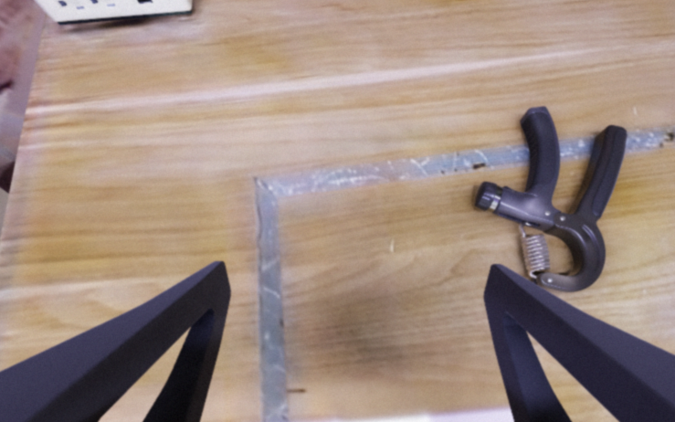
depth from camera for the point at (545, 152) 29.6cm
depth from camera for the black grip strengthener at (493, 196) 28.4cm
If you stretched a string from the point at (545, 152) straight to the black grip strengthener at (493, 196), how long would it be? 6.0cm
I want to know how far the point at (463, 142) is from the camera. 32.7cm
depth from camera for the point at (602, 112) 33.2cm
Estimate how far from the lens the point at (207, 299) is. 10.3cm
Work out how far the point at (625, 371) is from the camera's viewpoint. 5.9cm
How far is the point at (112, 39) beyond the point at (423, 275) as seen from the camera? 8.8cm
